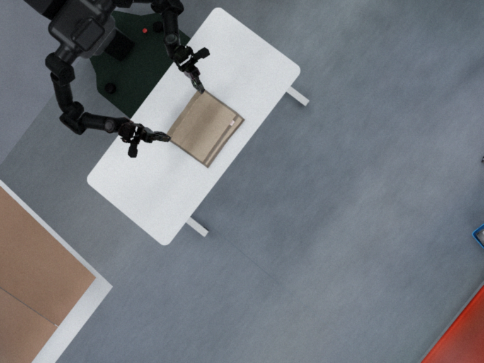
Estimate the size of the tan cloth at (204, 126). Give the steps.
Real size ≈ 33.2 cm
Edges: (186, 152), (223, 102)
Size in pixels = sqrt((223 - 186)^2 + (152 - 102)^2) = 62 px
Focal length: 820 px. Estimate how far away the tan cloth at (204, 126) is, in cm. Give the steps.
Distance from the camera = focal length * real size / size in pixels = 820 * 33.2 / 62 = 439.1 cm
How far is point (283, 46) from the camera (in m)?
5.18
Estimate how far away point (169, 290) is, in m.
5.22
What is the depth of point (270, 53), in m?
4.38
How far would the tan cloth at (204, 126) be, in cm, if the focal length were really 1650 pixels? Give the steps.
Distance from the camera = focal length * real size / size in pixels = 1650 * 33.2 / 62 = 883.5 cm
